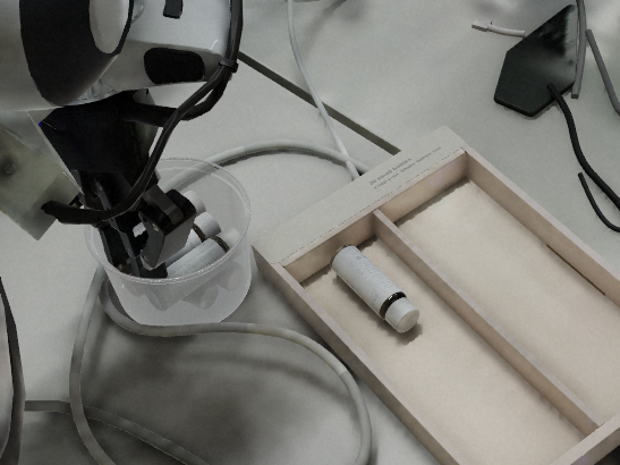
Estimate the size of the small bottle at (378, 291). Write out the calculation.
Real span ≈ 8.0 cm
Endpoints: (336, 250), (413, 326)
Span in pixels = √((413 − 336)² + (326 − 250)²) = 108 px
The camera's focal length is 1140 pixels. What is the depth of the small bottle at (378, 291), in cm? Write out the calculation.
Depth = focal length × real span ÷ span in pixels = 1140 × 8.0 ÷ 108 = 84.4 cm
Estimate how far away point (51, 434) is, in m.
0.77
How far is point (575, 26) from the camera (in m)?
1.00
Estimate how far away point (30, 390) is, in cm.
79.3
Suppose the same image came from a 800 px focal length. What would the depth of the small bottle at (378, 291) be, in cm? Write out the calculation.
Depth = focal length × real span ÷ span in pixels = 800 × 8.0 ÷ 108 = 59.3 cm
